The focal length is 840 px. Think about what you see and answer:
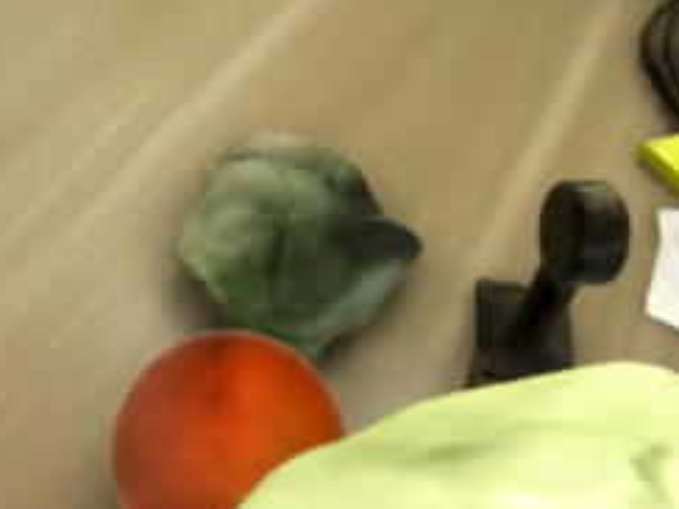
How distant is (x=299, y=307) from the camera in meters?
0.32

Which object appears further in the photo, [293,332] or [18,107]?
[18,107]

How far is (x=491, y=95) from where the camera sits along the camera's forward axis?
1.484ft

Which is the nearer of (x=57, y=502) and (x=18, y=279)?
(x=57, y=502)

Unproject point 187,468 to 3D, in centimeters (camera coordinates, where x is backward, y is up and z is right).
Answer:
(-23.1, -5.8, -4.2)

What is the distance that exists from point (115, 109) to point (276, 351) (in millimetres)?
214

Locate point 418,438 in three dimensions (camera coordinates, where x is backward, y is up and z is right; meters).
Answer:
(-0.174, -0.036, 0.015)

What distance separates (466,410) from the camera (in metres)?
0.19

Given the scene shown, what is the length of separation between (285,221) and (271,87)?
0.427ft

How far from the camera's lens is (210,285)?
1.066 ft

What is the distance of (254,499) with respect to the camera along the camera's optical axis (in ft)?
0.52

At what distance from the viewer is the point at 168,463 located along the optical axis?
23.3 centimetres

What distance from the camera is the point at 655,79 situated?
0.46 metres

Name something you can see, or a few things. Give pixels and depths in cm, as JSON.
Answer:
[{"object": "dark knob", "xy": [532, 337], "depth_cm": 33.4}]

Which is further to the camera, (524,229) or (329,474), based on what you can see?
(524,229)

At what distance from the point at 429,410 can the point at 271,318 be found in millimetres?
130

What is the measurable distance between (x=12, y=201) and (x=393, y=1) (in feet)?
0.84

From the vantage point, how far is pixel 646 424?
0.17 meters
